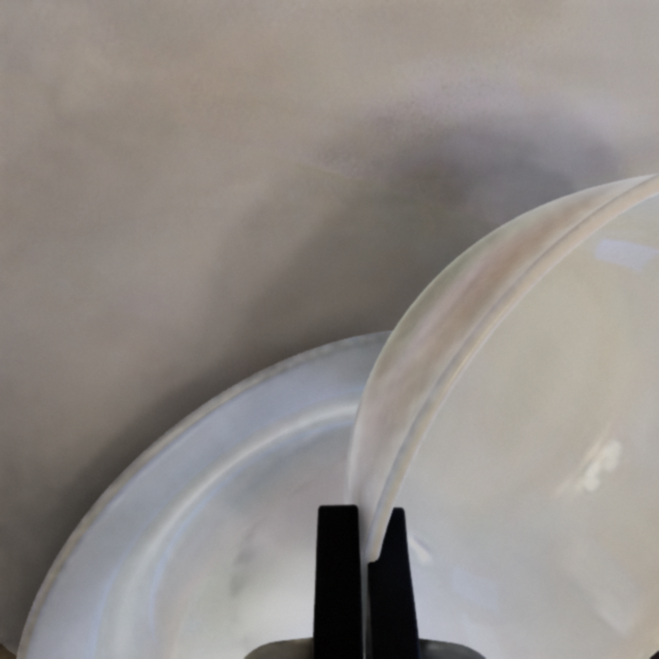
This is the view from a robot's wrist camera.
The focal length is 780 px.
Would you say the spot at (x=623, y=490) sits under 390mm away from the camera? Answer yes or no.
yes
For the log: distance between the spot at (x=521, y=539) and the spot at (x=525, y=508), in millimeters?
8
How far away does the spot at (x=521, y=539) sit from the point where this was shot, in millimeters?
213
